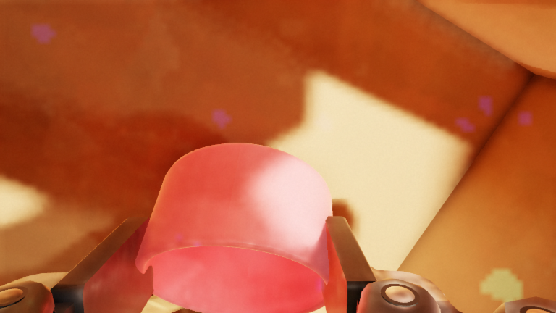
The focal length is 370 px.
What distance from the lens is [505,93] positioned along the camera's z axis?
14.4cm

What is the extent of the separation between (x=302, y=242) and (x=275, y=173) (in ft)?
0.060

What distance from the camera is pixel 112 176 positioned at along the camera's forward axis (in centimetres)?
12.9

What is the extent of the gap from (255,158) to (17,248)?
0.105 m

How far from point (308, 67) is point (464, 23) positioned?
0.053 m

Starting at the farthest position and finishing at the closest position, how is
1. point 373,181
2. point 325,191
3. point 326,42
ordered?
point 373,181 → point 326,42 → point 325,191

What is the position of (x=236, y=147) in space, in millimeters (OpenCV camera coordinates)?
(-11, -2, 95)

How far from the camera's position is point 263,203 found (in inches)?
3.34

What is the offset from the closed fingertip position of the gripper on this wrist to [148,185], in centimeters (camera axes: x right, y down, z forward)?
(-3.6, -1.5, 2.7)

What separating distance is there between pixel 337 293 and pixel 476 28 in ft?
0.320

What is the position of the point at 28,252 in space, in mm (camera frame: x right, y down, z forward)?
(-93, 36, 136)

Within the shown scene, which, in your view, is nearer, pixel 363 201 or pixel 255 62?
pixel 255 62

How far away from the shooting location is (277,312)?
0.375 ft

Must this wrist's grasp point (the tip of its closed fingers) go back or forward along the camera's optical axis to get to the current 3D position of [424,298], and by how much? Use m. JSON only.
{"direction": "back", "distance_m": 0.050}

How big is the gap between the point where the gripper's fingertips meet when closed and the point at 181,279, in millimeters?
24

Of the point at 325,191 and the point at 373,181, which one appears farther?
the point at 373,181

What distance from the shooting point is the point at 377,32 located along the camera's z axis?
0.410 ft

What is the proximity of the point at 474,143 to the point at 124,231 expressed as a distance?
13.6 cm

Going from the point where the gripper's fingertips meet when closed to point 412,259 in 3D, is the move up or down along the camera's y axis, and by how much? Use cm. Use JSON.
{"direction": "down", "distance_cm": 2.1}

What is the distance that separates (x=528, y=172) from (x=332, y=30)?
0.087 m

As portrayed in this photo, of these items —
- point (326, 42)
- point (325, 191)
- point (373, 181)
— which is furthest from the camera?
point (373, 181)

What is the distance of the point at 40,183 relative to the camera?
12.6cm

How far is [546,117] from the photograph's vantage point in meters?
0.133

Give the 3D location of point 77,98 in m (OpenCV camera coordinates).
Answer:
(-0.064, -0.018, 0.117)

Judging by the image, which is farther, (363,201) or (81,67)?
(363,201)

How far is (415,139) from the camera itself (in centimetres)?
14.5

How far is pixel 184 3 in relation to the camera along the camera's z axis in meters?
0.111
